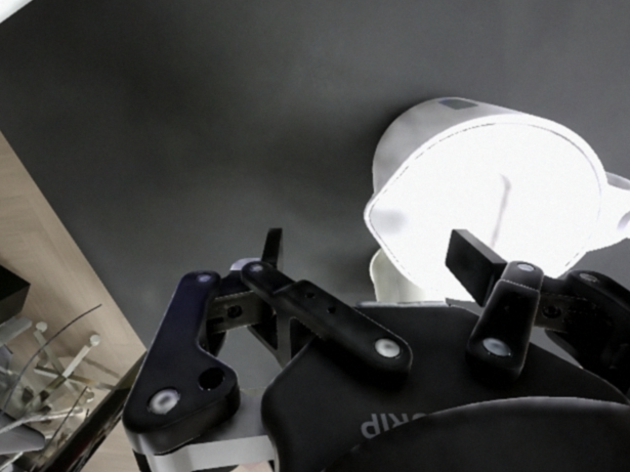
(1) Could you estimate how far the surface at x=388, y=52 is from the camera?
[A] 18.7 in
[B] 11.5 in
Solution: [B]
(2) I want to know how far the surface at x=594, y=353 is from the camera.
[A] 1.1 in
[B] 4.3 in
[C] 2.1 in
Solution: [B]
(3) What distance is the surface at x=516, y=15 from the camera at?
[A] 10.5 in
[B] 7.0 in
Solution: [A]
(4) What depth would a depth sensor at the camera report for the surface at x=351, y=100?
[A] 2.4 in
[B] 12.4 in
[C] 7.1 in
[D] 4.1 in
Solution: [B]
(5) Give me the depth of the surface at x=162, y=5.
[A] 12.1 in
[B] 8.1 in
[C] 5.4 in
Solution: [A]
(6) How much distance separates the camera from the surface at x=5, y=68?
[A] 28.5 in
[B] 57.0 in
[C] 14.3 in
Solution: [C]
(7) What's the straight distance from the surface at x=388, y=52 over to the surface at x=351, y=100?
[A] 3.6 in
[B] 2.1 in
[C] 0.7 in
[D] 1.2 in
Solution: [B]
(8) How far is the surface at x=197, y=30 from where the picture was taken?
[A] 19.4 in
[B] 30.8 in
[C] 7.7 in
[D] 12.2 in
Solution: [D]
